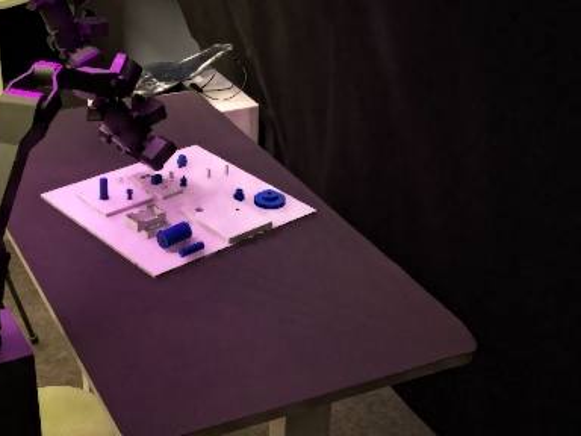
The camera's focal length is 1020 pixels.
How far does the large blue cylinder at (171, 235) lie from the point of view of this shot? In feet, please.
6.0ft, roughly.
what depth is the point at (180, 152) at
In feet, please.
About 7.2ft from the camera.
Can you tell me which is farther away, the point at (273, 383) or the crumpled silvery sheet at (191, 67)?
The crumpled silvery sheet at (191, 67), by depth.
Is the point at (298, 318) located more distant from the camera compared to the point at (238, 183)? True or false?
false
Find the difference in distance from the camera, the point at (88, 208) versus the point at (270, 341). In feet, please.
Roughly 1.1ft farther from the camera.
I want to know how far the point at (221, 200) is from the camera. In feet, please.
The camera is 6.5ft from the point at (221, 200).
